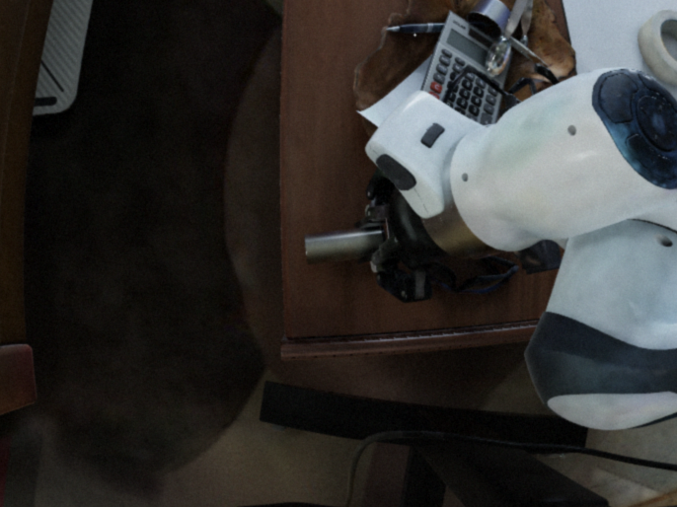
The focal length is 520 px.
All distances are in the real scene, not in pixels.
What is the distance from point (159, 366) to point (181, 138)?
17.60 inches

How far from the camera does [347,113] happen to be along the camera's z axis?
59.6 centimetres

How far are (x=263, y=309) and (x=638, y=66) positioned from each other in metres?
0.770

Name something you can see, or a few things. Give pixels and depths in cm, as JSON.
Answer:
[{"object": "metal measuring spoons", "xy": [493, 63], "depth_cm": 56.4}, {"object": "metal cylinder", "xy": [343, 248], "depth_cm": 51.6}, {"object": "small measuring cup", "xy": [494, 6], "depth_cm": 55.3}]

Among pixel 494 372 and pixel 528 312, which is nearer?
pixel 528 312

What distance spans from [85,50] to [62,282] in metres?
0.499

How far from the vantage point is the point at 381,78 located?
22.43 inches

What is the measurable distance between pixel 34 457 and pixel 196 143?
746 mm

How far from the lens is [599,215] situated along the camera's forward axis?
0.241 m

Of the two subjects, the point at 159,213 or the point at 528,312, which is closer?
the point at 528,312

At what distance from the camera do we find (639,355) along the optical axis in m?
0.223

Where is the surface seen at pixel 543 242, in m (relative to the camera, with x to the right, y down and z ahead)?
(0.164, -0.007, 0.393)

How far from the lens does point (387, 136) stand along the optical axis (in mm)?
333

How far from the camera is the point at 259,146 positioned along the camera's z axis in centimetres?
100.0

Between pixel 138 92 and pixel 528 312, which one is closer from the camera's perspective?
pixel 528 312

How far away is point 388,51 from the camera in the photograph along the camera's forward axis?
0.566 m

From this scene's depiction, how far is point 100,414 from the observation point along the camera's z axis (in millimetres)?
931

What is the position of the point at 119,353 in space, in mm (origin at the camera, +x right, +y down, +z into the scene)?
(-429, 200, 946)
